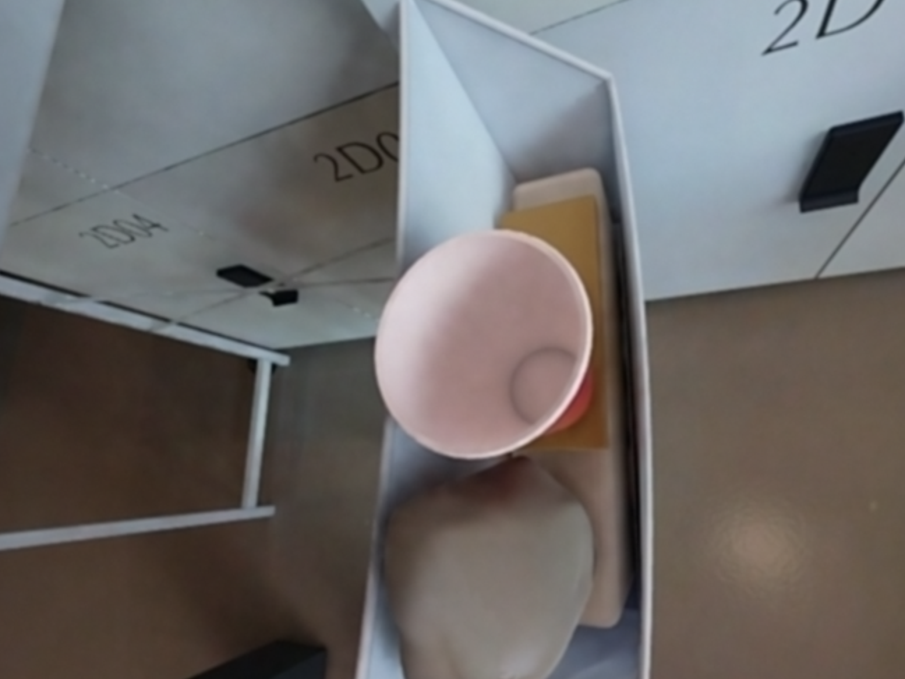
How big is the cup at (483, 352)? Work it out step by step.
True span: about 9.3 cm
Edge pixels: (481, 231), (485, 457)
Apparent span = sqrt((485 - 481)^2 + (457 - 231)^2) = 226 px
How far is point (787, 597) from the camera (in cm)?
61.7
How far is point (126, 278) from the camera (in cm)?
64.8
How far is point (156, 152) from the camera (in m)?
0.388
